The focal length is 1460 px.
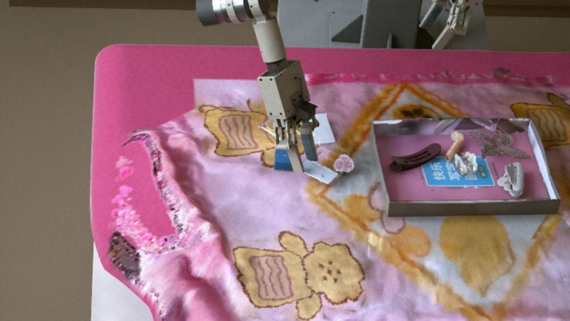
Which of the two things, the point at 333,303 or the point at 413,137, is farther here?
the point at 413,137

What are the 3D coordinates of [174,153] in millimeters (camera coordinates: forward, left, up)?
(2665, 203, 13)

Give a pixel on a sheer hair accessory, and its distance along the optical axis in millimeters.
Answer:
(505, 137), 2774 millimeters

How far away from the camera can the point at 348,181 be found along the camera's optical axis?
2670 millimetres

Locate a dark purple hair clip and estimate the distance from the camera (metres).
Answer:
(416,160), 2.705 metres

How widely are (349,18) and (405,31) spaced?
209 mm

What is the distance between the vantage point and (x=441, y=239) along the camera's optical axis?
2.57m

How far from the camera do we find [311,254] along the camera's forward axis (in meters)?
2.51

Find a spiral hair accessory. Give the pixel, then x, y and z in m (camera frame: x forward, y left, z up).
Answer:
[457,146], at (2.741, -0.324, 0.026)

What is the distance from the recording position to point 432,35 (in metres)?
3.42

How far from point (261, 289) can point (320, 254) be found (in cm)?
13.4

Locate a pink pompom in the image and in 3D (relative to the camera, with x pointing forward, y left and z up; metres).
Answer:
(346, 160), at (2.665, -0.112, -0.001)

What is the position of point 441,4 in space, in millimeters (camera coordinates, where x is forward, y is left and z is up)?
(2774, -297, 296)

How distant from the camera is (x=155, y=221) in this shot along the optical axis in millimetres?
2525

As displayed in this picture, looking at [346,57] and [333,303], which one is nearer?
[333,303]

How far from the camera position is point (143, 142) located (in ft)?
8.77

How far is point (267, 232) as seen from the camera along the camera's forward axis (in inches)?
100.29

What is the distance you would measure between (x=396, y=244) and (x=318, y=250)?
14.0 centimetres

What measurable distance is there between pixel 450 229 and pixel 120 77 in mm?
733

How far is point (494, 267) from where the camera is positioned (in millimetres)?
2525

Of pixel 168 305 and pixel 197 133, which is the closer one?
pixel 168 305
